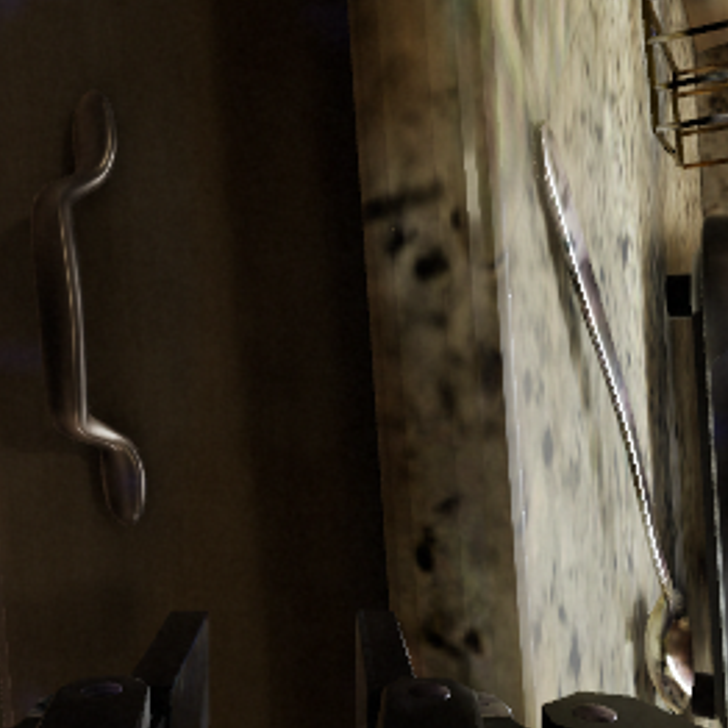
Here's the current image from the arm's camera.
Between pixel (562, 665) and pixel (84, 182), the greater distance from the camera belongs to pixel (84, 182).
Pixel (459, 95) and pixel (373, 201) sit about 2.7 centimetres from each other.
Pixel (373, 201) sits 16.1 centimetres from the camera.
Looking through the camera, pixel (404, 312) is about 15.9 centimetres away.
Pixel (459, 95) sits 15.1 centimetres from the camera.
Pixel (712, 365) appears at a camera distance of 37.2 centimetres.
